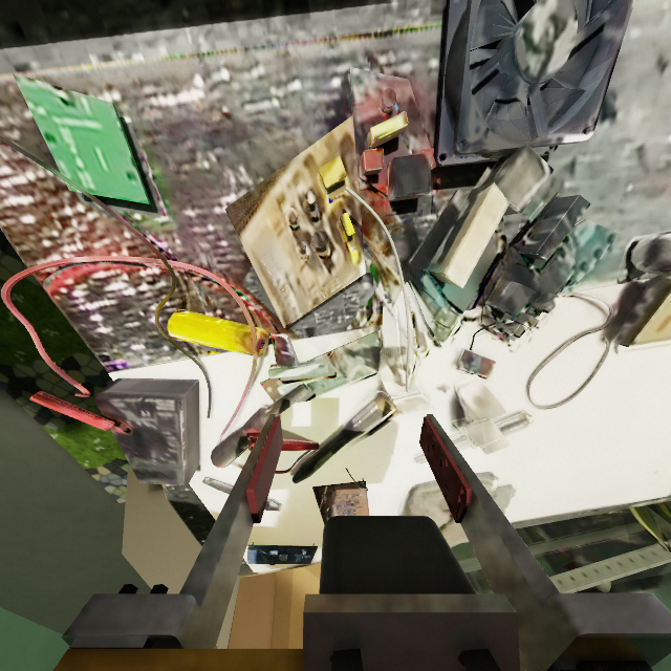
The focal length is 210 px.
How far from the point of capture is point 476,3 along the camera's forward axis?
9.5cm

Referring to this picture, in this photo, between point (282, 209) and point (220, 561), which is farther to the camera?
point (282, 209)

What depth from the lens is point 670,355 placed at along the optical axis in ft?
0.740

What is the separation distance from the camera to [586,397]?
0.791 ft

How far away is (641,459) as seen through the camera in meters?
0.307

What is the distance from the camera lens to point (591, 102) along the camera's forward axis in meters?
0.113

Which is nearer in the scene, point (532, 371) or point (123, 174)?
point (123, 174)

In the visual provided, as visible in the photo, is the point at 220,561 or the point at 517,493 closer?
the point at 220,561

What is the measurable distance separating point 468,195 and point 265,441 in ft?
0.633

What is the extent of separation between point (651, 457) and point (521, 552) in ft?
1.612

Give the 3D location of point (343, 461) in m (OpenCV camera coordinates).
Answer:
(0.009, 0.152, 0.249)

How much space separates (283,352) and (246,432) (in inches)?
3.27

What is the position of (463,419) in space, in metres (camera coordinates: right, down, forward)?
(0.148, 0.097, 0.238)

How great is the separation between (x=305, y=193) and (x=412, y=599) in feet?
0.516

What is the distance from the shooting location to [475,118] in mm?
112

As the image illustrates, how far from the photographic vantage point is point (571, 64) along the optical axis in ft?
0.373

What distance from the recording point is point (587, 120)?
116 mm
